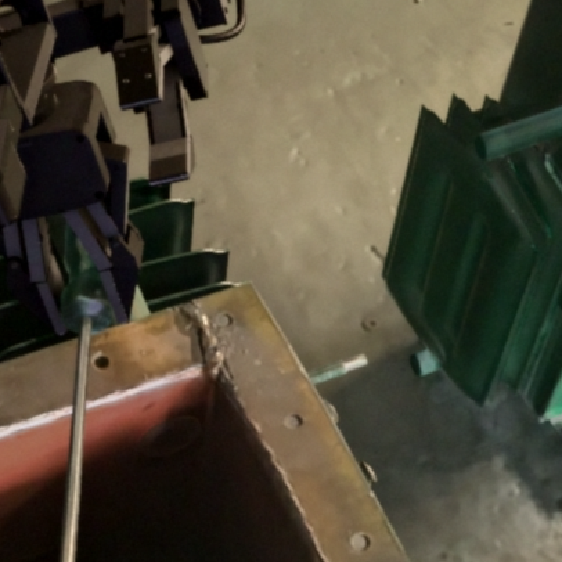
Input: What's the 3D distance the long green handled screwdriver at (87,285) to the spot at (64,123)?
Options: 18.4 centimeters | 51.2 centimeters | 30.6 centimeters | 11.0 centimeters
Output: 11.0 centimeters
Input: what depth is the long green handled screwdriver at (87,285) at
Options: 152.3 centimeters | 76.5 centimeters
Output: 76.5 centimeters
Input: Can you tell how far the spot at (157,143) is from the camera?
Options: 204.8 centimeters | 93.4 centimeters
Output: 93.4 centimeters
